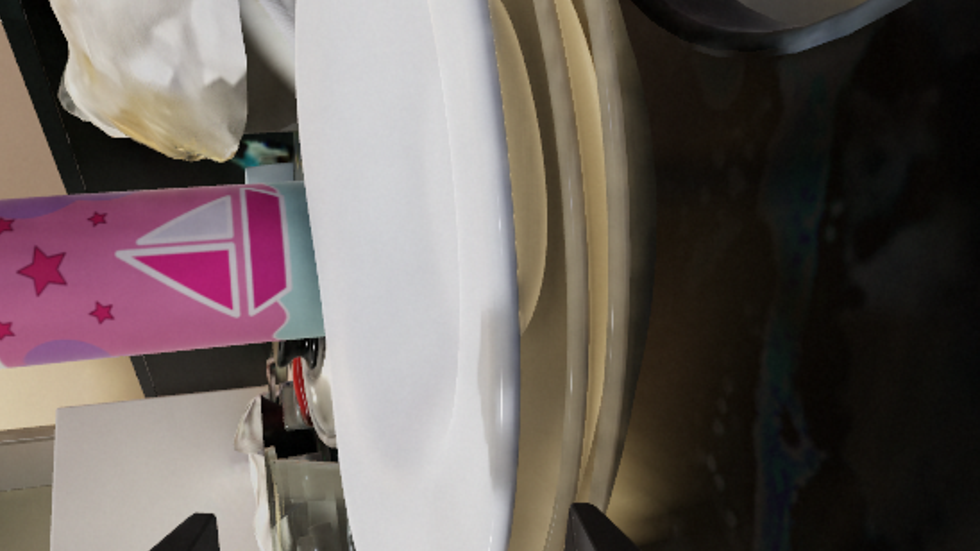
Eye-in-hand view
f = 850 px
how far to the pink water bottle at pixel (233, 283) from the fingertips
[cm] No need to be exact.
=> My estimate: 24 centimeters.
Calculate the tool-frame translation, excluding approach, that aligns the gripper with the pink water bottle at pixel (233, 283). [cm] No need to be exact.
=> You'd move 7 centimeters left and 7 centimeters down.
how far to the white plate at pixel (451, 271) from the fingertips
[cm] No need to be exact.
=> My estimate: 15 centimeters.
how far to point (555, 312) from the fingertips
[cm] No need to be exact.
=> My estimate: 9 centimeters.
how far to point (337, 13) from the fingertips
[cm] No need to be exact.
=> My estimate: 20 centimeters.
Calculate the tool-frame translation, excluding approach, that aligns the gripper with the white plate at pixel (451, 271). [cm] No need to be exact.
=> Move 1 centimeter right and 3 centimeters down.
